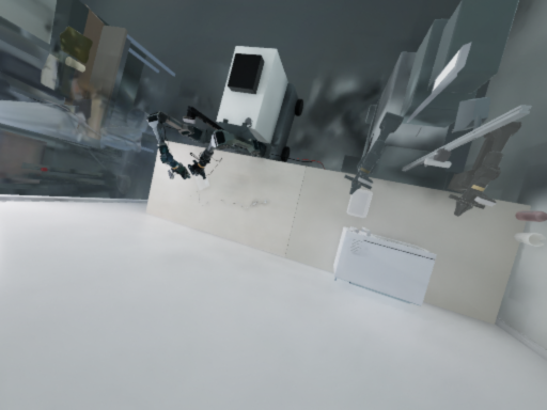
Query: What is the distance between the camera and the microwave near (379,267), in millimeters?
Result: 1034
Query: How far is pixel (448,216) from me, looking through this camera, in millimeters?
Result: 1157
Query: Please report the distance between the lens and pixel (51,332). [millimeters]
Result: 468
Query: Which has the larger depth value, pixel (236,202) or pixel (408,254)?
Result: pixel (236,202)
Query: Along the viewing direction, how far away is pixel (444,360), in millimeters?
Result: 693
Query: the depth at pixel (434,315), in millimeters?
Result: 1035
